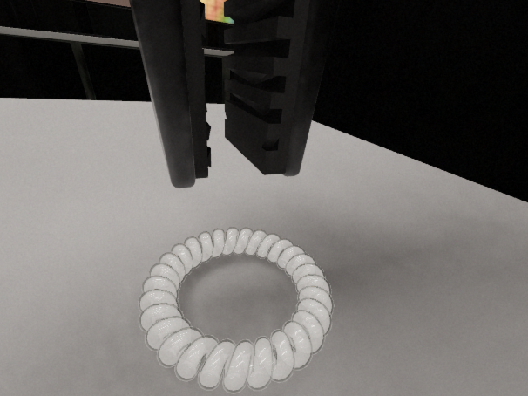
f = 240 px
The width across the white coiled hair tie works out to 0.046 m.
